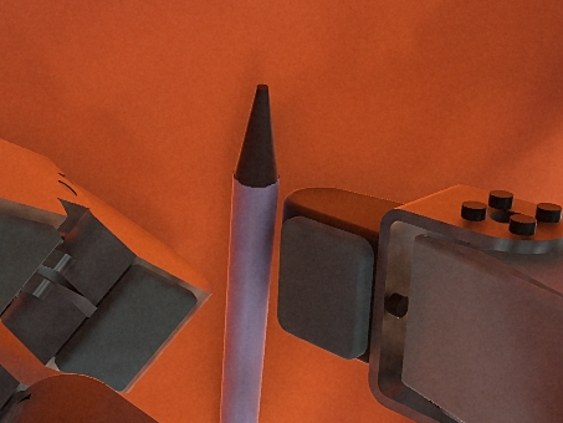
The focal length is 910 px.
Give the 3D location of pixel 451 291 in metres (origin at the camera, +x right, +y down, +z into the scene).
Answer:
(0.026, 0.012, 0.141)

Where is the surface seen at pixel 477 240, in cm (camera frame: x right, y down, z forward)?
(2.9, 0.4, 13.6)

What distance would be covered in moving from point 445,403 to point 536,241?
0.101 ft

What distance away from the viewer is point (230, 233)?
0.169 m

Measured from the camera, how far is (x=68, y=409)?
0.209 feet

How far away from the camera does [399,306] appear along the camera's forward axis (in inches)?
5.92

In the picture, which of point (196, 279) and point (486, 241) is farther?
point (196, 279)

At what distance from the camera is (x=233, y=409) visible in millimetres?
193

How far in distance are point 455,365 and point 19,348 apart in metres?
0.077

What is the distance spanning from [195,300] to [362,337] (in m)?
0.029

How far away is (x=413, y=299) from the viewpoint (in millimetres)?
148

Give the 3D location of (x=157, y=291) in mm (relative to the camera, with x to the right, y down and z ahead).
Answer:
(-21, 13, 152)

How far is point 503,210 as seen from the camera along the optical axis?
145 millimetres

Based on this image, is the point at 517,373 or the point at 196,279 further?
the point at 196,279

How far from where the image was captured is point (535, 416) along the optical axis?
0.431 ft

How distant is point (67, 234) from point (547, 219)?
0.077 metres

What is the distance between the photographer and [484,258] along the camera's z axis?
0.445 ft

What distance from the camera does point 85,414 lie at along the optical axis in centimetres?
6.4

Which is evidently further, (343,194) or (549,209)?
(343,194)

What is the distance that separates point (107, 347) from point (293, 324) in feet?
0.107

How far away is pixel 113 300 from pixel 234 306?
33 millimetres
